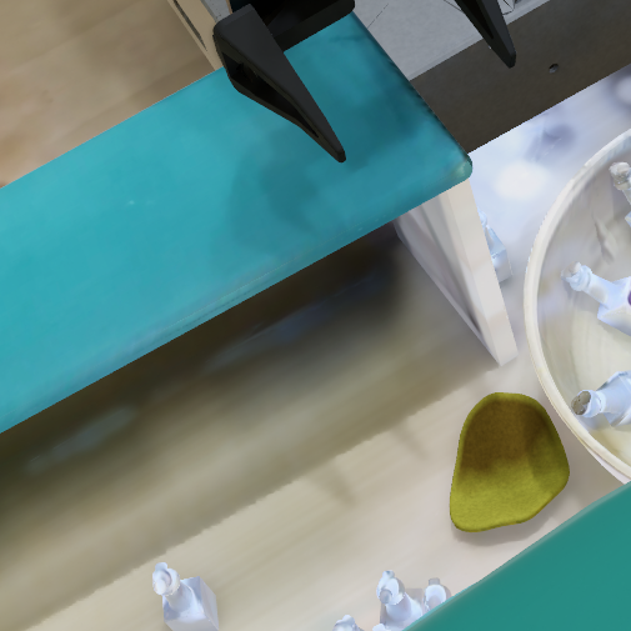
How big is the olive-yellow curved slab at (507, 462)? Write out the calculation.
Actual size ≈ 7.0 cm
Edges: (456, 462), (568, 462)
Size in the image = 568 − 456 = 112 px
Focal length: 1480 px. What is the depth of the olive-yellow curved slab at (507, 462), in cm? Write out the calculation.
Distance = focal length × actual size / size in the image = 1480 × 7.0 / 112 = 92.5 cm
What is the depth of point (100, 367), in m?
0.76
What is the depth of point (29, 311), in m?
0.78
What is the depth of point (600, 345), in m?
0.91
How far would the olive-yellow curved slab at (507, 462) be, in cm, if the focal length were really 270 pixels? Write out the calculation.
Distance = focal length × actual size / size in the image = 270 × 7.0 / 112 = 16.9 cm
